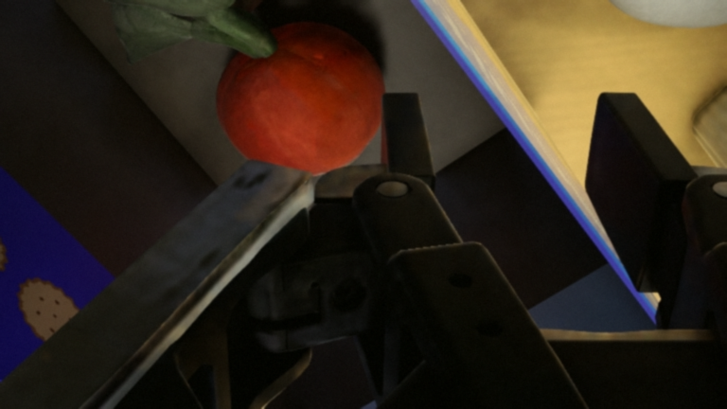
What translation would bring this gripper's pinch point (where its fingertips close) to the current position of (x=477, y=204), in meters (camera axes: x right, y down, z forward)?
(0.027, 0.014, 0.244)

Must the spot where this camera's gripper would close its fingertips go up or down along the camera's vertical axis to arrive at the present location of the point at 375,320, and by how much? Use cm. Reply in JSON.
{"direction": "down", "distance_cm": 3.1}

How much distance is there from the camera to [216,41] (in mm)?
376

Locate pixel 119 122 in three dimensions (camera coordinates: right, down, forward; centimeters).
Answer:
(-11.5, -3.9, 40.9)

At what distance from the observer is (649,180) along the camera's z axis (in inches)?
5.55

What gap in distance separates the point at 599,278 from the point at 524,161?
0.355 ft

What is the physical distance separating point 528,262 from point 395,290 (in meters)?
0.261

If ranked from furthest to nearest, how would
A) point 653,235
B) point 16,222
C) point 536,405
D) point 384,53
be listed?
point 384,53
point 16,222
point 653,235
point 536,405

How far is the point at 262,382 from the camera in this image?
125 millimetres

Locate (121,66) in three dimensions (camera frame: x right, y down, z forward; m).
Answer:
(-0.123, -0.070, 0.440)

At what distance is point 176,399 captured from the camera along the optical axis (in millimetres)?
88

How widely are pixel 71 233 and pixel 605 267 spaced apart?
7.83 inches

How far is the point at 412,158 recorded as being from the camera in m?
0.141

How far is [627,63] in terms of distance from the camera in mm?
447

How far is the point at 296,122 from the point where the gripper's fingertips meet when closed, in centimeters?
21.7

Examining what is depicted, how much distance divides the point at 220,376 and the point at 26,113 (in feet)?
0.872

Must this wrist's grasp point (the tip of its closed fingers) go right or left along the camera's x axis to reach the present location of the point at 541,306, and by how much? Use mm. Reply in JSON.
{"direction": "right", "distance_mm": 40}

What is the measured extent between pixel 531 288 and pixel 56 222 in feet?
0.598

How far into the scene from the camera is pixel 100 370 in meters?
0.087

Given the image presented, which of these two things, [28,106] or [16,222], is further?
[28,106]

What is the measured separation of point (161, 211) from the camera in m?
0.393

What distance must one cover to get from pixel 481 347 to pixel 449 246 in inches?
0.75

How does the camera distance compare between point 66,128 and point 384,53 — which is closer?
point 66,128

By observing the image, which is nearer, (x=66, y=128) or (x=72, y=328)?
(x=72, y=328)

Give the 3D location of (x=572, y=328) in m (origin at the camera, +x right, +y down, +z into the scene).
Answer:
(0.075, 0.045, 0.313)

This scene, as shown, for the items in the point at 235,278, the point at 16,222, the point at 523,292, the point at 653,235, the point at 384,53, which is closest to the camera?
the point at 235,278

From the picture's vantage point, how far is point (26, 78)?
14.07 inches
